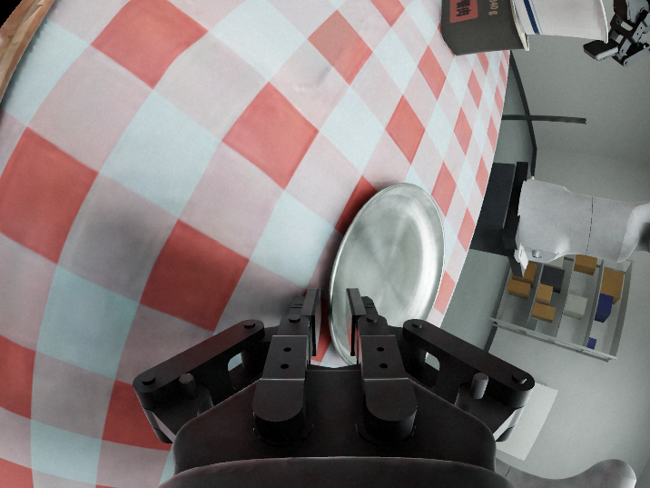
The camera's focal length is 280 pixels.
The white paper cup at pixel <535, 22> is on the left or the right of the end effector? Right.
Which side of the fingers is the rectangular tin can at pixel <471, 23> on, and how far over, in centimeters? 13 centimeters right.
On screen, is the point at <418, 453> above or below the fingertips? Below.
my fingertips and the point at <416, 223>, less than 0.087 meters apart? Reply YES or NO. NO.
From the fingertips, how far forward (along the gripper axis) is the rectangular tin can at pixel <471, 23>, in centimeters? 9 centimeters.
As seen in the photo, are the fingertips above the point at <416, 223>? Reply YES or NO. NO.
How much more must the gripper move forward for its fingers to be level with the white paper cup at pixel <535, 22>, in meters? 0.06 meters.
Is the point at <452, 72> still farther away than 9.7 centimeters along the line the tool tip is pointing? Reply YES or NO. YES.
